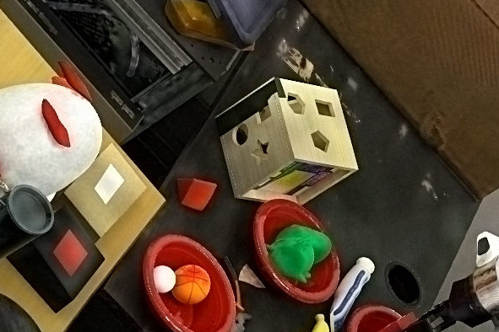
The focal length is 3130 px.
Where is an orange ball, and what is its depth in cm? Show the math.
Pixel: (188, 292)
Edges: (187, 304), (195, 265)
Apparent size = √((195 - 187)² + (304 - 265)²) = 40 px
Real size ≈ 5.8 cm
Distance from the camera = focal length × real size / apparent size = 3130 × 5.8 / 40 = 453.9 cm
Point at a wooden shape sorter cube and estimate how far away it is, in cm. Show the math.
Pixel: (290, 173)
Edges: (224, 158), (346, 125)
Apparent size = √((346 - 224)² + (158 - 125)²) = 126 px
Real size ≈ 19.9 cm
Distance from the camera = focal length × real size / apparent size = 3130 × 19.9 / 126 = 494.3 cm
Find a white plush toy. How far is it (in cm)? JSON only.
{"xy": [61, 136], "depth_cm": 432.3}
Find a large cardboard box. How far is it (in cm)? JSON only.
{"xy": [482, 61], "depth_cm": 518.8}
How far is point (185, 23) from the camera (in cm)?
482.8
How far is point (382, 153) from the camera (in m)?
5.21
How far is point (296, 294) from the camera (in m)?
4.78
